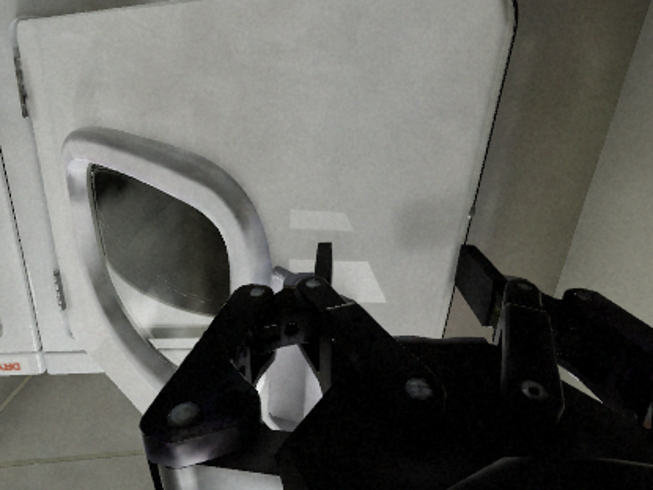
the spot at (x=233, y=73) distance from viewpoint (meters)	0.22
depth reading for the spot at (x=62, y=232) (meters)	0.51
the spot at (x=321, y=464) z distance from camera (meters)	0.07
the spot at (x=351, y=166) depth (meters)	0.18
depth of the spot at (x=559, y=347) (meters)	0.12
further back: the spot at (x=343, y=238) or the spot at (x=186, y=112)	spot at (x=186, y=112)
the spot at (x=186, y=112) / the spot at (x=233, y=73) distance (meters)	0.06
